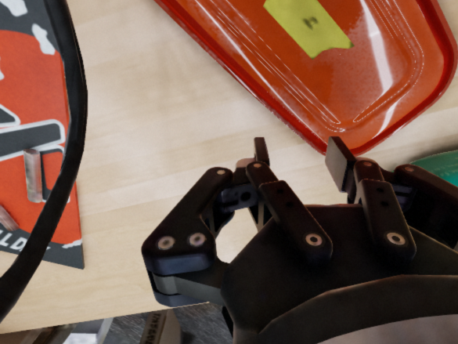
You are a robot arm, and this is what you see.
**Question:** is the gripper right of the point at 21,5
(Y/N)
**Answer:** Y

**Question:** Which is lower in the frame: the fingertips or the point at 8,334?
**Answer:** the point at 8,334

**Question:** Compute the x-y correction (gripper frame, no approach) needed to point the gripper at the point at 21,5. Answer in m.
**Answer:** left by 0.175 metres, then up by 0.086 metres

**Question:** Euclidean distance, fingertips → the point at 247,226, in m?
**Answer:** 0.136 metres

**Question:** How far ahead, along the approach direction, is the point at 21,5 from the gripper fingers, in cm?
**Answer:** 3.2 centimetres

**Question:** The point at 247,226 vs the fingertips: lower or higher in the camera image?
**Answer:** lower

